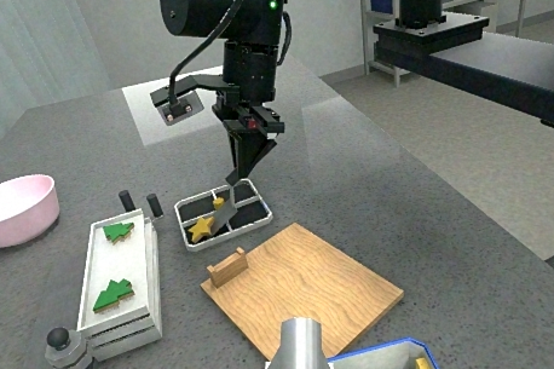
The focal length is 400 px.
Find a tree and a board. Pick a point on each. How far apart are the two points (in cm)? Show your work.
Tree: pixel (121, 289), depth ≈ 36.8 cm
Board: pixel (243, 286), depth ≈ 40.3 cm
Difference in the image plane ≈ 10.9 cm
Depth difference = 40.3 - 36.8 = 3.5 cm
Straight-line distance = sqrt(difference in the image plane^2 + depth difference^2) = sqrt(10.9^2 + 3.5^2) = 11.4 cm
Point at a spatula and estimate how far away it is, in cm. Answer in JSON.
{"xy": [229, 205], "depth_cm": 49.6}
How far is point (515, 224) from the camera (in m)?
1.572
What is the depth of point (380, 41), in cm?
62.9
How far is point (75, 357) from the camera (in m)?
0.322
